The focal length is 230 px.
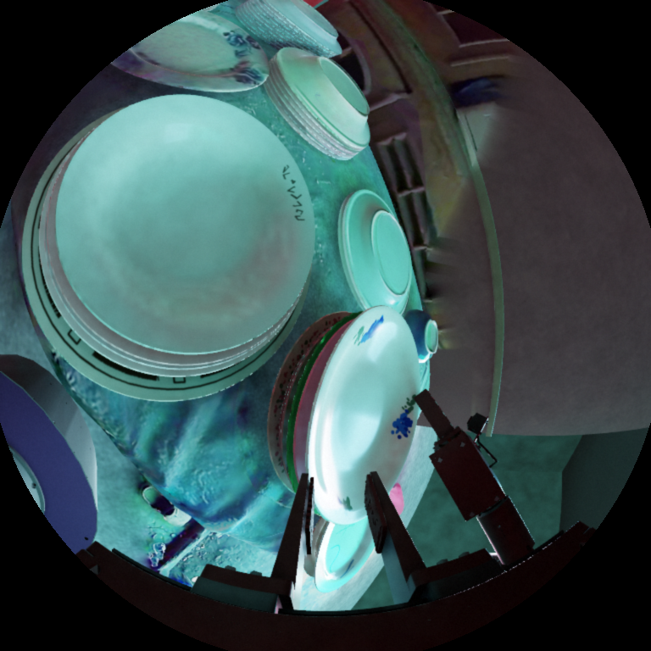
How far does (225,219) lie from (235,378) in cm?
12.2

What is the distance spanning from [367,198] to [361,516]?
44.8cm

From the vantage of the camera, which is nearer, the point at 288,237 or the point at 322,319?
the point at 288,237

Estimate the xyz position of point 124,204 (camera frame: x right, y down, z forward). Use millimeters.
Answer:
(-125, -75, 93)

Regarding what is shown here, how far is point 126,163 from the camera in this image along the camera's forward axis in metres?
0.082

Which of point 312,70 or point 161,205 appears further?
point 312,70

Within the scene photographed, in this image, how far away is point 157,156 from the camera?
0.102 metres

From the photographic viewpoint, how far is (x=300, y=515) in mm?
75

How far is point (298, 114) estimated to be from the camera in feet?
0.743

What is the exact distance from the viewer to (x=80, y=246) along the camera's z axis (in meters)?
0.062

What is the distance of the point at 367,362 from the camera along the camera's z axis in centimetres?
25.1

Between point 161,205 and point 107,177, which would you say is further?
point 161,205

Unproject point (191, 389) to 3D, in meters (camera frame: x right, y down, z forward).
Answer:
(-0.091, 0.043, 0.136)

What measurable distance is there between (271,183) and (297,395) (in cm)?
17.1

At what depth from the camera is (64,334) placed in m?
0.072

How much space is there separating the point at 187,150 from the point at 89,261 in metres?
0.113

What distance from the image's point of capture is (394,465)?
0.871 feet

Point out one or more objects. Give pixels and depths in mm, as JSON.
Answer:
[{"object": "floral rim plate", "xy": [253, 75], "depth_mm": 163}, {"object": "green plate", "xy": [324, 340], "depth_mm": 192}, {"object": "upturned soup dish", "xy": [331, 105], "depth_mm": 229}, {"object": "upturned plate", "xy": [384, 243], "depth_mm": 347}]
